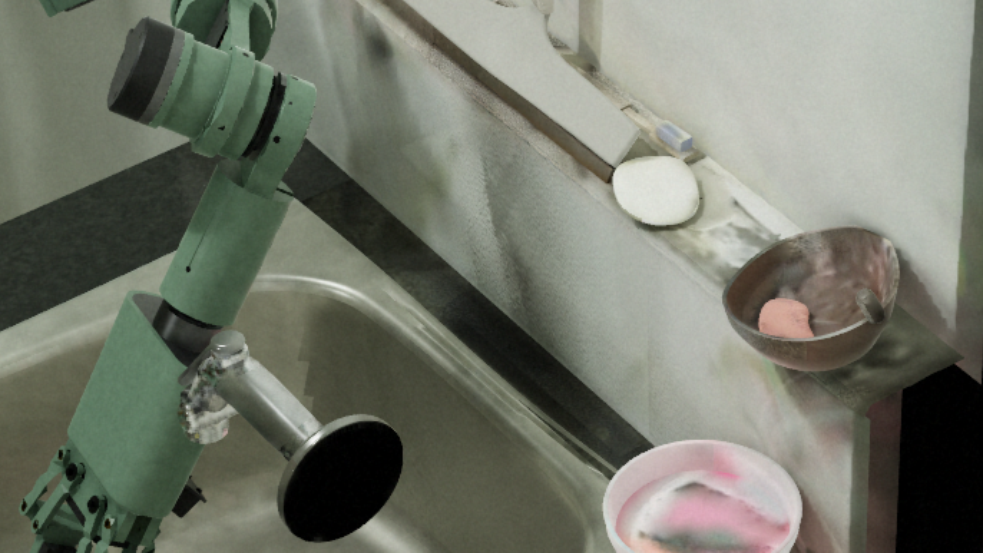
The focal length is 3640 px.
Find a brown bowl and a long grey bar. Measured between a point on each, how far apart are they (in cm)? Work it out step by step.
Brown bowl: at (823, 267), depth ~ 211.2 cm
Long grey bar: at (513, 53), depth ~ 227.7 cm
Difference in the image plane ~ 22.3 cm
Depth difference = 227.7 - 211.2 = 16.5 cm
Distance = sqrt(difference in the image plane**2 + depth difference**2) = sqrt(22.3**2 + 16.5**2) = 27.7 cm
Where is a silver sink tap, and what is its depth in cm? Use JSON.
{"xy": [222, 344], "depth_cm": 186.2}
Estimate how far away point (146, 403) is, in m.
2.029
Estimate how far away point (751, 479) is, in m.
2.161
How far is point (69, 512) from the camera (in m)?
2.132
